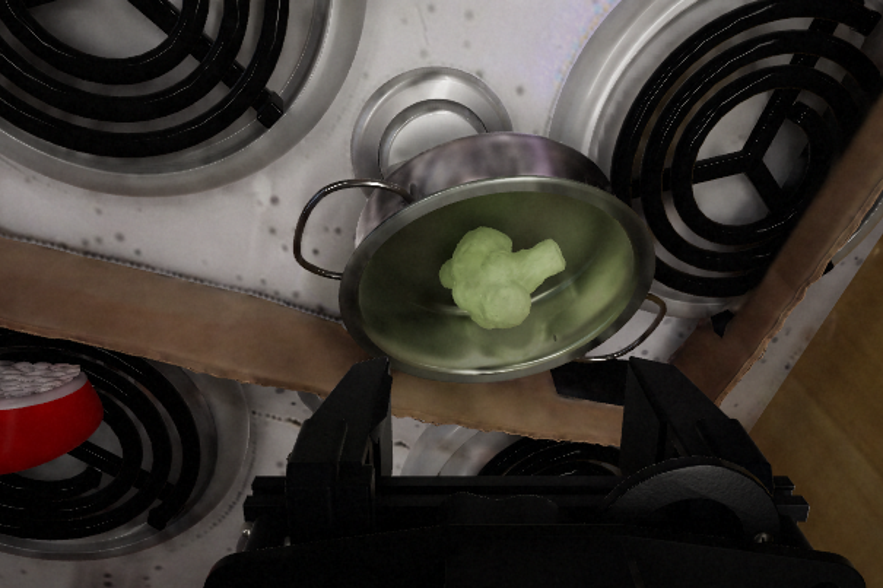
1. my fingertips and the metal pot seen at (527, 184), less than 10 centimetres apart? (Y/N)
Y
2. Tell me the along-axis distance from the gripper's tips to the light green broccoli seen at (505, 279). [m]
about 0.068 metres
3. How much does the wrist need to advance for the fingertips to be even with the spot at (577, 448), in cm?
about 10.9 centimetres
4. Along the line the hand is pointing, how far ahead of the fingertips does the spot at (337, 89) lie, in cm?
about 8.0 centimetres
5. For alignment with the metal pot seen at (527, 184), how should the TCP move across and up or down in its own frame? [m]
right: 0.007 metres, then up: 0.044 metres
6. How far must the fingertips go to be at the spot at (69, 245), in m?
about 0.158 metres
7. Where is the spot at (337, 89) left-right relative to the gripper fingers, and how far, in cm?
left: 4.6 centimetres
